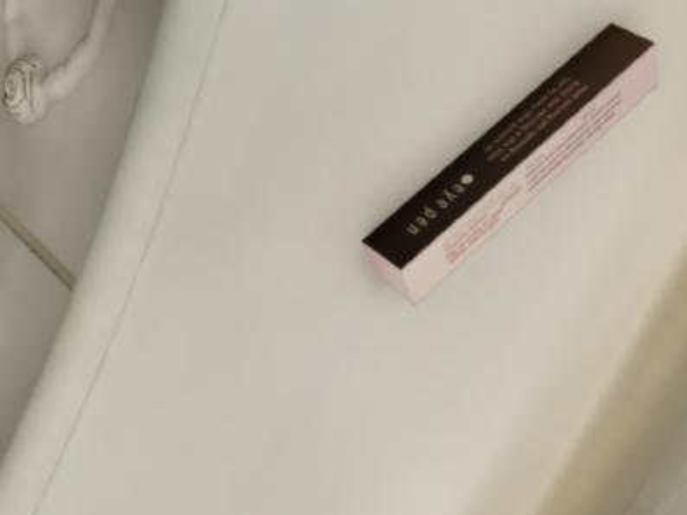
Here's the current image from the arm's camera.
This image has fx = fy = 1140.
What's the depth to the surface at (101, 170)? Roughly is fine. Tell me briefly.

Depth: 14 in.

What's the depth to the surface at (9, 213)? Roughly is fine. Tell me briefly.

Depth: 15 in.

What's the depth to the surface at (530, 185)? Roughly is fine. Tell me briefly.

Depth: 16 in.

